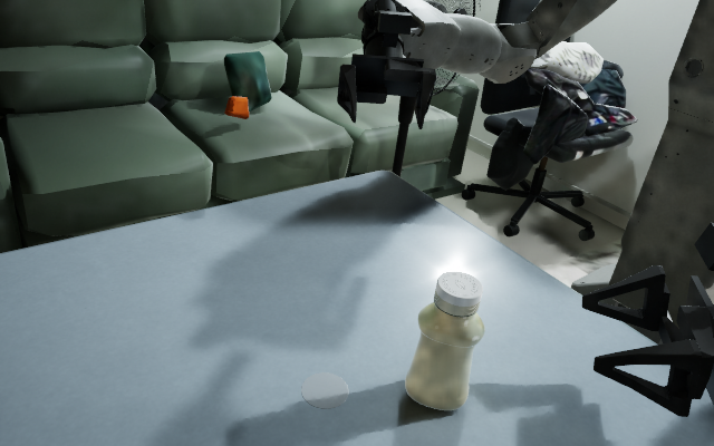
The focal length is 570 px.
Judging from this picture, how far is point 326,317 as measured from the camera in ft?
2.15

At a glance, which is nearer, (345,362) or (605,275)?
(345,362)

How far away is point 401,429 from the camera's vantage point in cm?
52.6

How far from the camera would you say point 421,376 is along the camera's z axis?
537 mm

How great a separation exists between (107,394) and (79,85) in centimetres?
176.4

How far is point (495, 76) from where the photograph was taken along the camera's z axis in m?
1.20

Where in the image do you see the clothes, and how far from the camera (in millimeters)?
[616, 118], 2250 millimeters

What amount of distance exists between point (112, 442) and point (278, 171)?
63.12 inches

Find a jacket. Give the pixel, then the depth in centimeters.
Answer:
[558,108], 211.5 centimeters

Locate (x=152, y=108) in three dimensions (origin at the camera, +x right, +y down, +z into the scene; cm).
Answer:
(-77.7, -43.4, 216.8)

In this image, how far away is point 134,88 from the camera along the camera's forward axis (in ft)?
6.97

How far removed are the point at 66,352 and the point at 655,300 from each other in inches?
23.01

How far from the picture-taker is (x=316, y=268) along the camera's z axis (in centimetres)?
73.6

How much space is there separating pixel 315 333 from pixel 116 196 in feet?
4.31

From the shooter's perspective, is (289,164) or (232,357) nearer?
(232,357)

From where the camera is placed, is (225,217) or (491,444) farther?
(225,217)

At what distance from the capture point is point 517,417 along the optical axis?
55.2cm

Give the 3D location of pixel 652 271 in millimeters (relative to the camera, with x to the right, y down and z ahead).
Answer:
(287, 47, 555)

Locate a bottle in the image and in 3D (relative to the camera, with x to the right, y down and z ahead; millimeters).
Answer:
[432,384], at (71, 151, 535)

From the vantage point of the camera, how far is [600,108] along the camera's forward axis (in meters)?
2.23
